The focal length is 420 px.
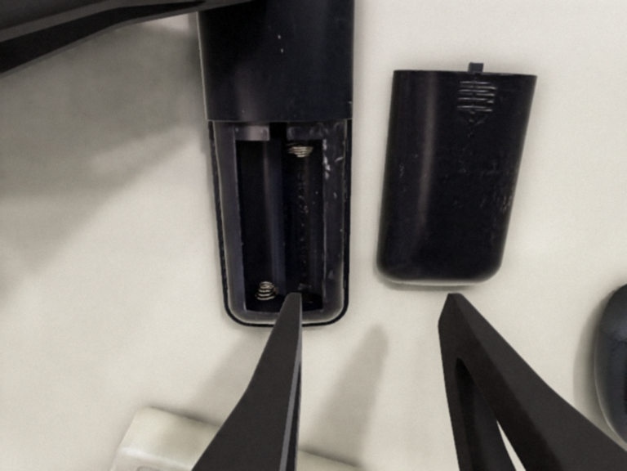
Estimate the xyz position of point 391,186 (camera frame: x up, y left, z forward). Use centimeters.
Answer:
(1.3, -2.2, 11.7)

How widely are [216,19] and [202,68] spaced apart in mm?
12

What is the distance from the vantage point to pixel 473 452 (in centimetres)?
9.2

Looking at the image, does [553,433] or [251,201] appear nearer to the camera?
[553,433]

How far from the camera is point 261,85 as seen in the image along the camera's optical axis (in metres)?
0.10

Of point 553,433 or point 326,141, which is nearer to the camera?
point 553,433

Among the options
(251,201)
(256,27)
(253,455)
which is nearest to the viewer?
(253,455)

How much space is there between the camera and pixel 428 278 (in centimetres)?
12.1

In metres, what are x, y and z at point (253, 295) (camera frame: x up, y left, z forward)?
(-0.018, 0.018, 0.127)

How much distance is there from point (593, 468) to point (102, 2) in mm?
98

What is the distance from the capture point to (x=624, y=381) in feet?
0.43

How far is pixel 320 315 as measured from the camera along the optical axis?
121 mm

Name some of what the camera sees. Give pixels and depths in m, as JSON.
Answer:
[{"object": "black battery cover", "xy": [442, 213], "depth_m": 0.113}]

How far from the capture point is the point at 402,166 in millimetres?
113

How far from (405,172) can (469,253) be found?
2.8 cm

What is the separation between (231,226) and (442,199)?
0.186ft

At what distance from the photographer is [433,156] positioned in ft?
0.36

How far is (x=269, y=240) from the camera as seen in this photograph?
0.12 metres
